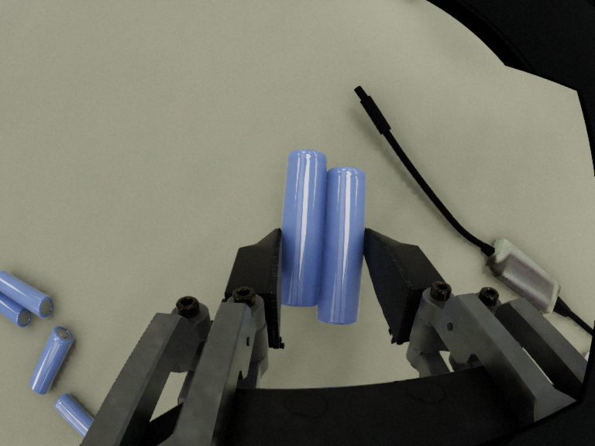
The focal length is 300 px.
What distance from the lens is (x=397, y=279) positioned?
8.5cm

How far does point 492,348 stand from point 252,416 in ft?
0.14

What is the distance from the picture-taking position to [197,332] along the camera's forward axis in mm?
62

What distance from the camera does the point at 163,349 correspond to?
44 millimetres

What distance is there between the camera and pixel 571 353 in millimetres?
36

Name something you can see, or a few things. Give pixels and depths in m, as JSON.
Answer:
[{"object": "black cable", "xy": [531, 285], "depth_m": 0.174}, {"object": "light blue battery", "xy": [303, 199], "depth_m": 0.121}]

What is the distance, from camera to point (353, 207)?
0.399 ft

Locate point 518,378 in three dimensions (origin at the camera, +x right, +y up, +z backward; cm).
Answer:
(3.5, -2.5, -3.5)

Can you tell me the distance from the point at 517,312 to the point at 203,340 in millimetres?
70

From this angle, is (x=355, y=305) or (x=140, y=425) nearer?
(x=140, y=425)

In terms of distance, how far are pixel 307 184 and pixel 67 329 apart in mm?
205

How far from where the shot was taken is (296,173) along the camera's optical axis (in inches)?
4.88

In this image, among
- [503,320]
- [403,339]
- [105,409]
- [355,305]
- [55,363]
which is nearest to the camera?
[105,409]

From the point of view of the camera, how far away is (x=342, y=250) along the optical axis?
119mm

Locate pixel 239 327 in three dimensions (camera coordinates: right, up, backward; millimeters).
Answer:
(-10, -18, -51)

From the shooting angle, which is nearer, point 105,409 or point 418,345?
point 105,409

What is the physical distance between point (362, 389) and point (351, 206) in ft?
0.28

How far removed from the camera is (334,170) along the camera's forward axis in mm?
126
